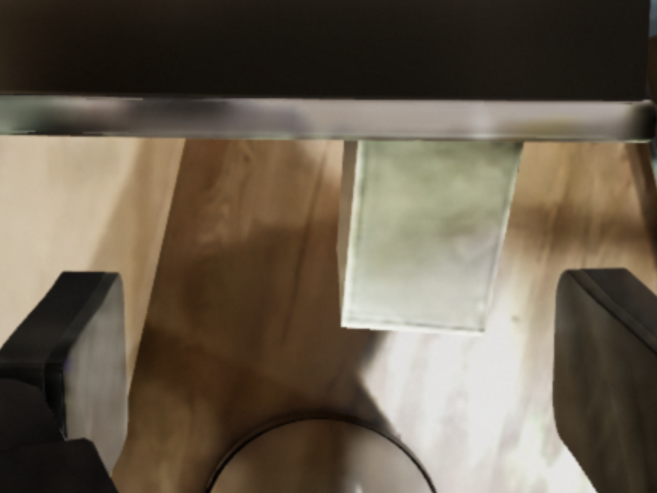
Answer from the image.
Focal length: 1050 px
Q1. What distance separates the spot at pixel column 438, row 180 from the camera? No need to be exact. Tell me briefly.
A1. 16 centimeters from the camera.

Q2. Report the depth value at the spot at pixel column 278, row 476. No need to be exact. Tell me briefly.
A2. 106 centimeters, roughly.

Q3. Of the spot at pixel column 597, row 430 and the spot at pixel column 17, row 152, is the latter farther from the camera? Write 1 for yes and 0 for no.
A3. 1

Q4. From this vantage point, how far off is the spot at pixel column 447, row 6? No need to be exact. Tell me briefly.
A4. 12 centimeters, roughly.

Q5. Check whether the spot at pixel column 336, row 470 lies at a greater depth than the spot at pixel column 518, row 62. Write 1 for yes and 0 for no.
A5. 1

